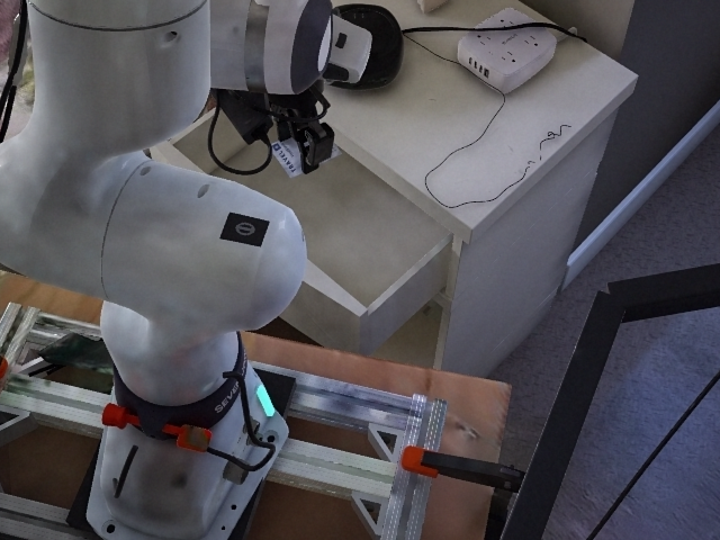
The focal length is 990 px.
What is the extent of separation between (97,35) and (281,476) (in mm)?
566

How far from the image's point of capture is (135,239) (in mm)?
677

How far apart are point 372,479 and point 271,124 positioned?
38.8 cm

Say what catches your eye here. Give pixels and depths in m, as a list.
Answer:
- white power strip [511, 63]: 1.324 m

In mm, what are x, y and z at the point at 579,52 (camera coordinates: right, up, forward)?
(309, 306, 1389)

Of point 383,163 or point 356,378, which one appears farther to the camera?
point 383,163

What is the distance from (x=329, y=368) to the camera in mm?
1106

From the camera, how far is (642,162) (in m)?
1.908

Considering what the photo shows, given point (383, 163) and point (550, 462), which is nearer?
point (550, 462)

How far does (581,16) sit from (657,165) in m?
0.663

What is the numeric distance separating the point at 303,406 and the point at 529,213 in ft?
1.729

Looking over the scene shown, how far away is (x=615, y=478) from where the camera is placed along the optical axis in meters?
1.769

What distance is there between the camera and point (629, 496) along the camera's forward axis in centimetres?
175.2

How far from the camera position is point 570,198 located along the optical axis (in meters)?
1.525

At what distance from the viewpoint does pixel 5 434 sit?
1038mm

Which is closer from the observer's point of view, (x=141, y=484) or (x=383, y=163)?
(x=141, y=484)

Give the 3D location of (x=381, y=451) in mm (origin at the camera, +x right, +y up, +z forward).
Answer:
(23, -188, 1024)

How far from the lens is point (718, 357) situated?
189.1 centimetres
